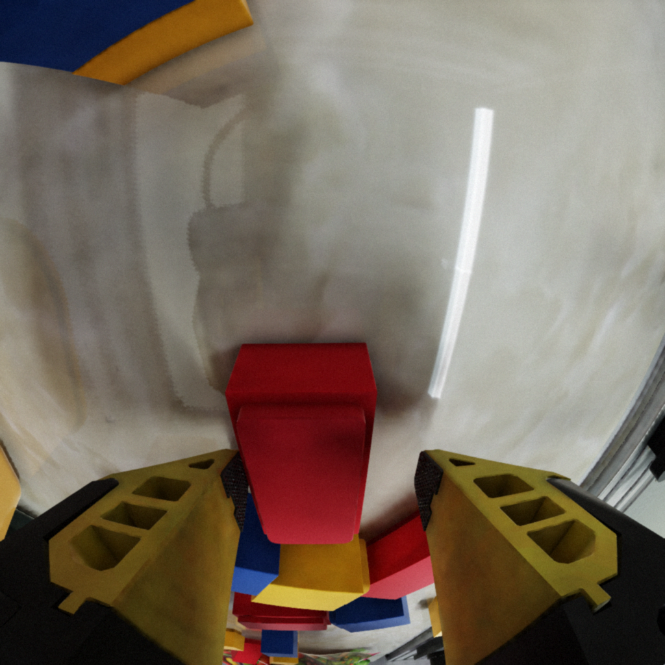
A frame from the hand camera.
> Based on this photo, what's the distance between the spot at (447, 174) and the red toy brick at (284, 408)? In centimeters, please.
6.1 centimetres
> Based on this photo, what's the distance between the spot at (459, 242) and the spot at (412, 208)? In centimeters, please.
1.4 centimetres
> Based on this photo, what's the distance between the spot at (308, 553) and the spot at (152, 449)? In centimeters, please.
7.2 centimetres
